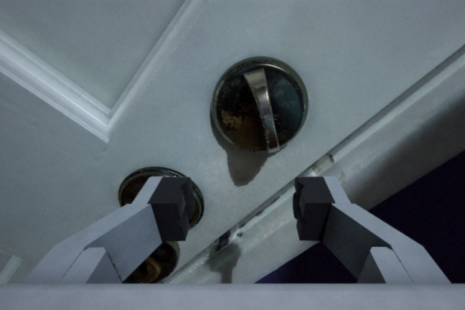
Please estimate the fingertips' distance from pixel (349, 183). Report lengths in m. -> Around 0.096 meters.
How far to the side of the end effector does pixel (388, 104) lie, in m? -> Right: 0.093 meters.
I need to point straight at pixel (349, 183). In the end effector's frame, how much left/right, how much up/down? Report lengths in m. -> Right: 0.071 meters, then down: 0.038 meters.
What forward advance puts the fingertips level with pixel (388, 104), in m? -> Around 0.073 meters.
